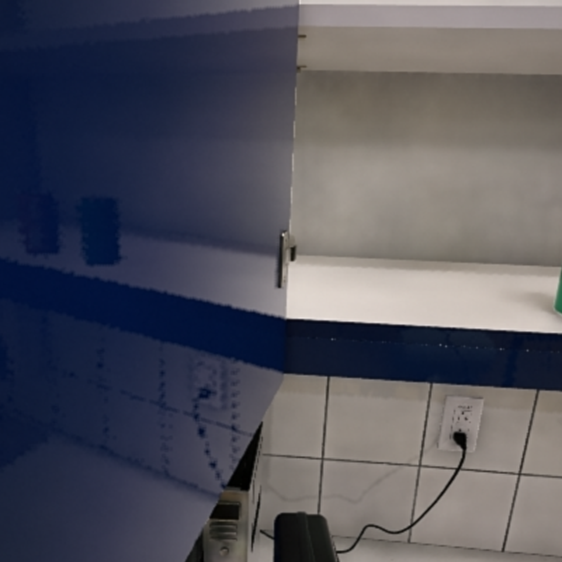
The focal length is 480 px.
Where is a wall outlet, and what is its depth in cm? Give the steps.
Location: (471, 409)
Endpoints: (441, 420), (479, 426)
Span in pixels = √((479 - 441)² + (426 - 420)²) = 38 px
Physical span ≈ 7.5 cm
Depth = focal length × physical span / span in pixels = 480 × 7.5 / 38 = 94.7 cm
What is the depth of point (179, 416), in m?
0.29
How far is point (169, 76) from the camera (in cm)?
23.5
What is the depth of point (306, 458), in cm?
102.1
